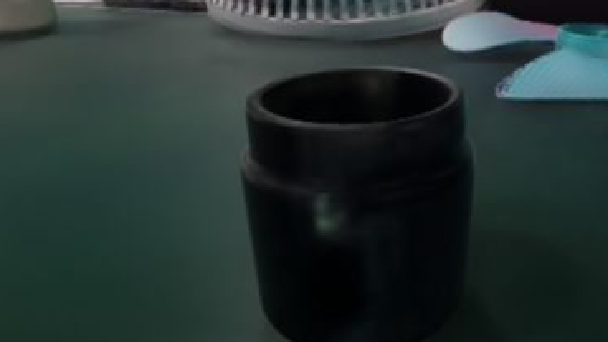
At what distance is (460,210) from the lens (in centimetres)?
7.0

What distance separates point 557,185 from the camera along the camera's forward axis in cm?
11.8

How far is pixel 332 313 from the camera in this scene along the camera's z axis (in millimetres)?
71

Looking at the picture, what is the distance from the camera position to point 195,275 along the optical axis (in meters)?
0.101

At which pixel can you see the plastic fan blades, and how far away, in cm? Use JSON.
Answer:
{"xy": [575, 75], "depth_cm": 19.4}

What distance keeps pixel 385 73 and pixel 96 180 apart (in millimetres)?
91

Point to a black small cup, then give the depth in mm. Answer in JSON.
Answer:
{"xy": [367, 263], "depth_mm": 67}

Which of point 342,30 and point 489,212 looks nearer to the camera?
point 489,212

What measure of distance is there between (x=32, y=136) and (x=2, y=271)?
86mm

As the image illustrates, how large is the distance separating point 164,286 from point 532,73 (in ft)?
0.568

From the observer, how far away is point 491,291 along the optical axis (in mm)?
85

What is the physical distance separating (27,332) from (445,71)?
19.8 centimetres

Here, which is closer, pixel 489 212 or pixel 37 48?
pixel 489 212

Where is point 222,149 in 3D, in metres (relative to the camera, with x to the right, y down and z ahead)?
(-0.023, -0.006, 0.162)

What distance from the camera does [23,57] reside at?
312 millimetres

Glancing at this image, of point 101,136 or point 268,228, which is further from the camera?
point 101,136

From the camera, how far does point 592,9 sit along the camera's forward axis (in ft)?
1.003

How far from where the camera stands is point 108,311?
0.311ft

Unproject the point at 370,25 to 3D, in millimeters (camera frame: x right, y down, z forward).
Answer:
(44, -89, 307)
